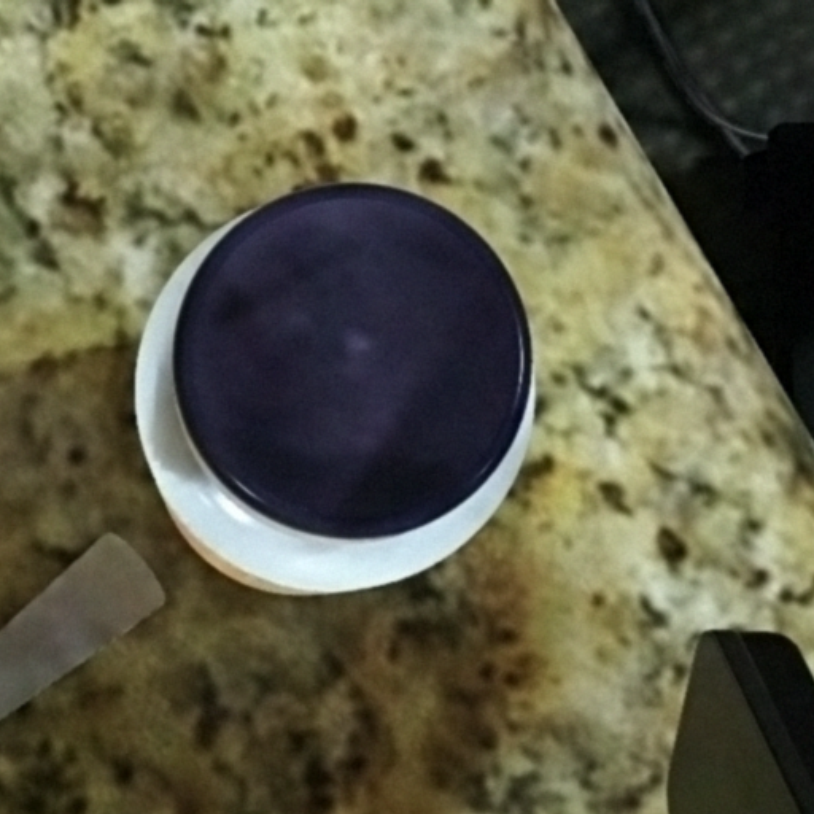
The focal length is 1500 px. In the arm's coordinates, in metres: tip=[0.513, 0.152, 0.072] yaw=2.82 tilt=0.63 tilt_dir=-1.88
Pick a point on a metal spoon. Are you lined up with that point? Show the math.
Metal spoon: pixel (50, 622)
Going straight down, the gripper lands at: (233, 626)
Offset right in the image ≈ -0.033 m
Offset up in the image ≈ 0.001 m
Image right, in the arm's axes = (cos(yaw), sin(yaw)) = (cos(2.82), sin(2.82)) = (-0.949, 0.316)
Image up, in the arm's axes = (-sin(yaw), cos(yaw)) = (-0.316, -0.949)
Move = offset right × image right + offset up × image up = -0.033 × (-0.949, 0.316) + 0.001 × (-0.316, -0.949) = (0.031, -0.011) m
Goal = tip + move = (0.513, 0.152) + (0.031, -0.011) = (0.544, 0.141) m
Distance to move = √(0.031² + (-0.011)²) = 0.033 m
Lined up (within 0.02 m)? 0.033 ≥ 0.02, so no
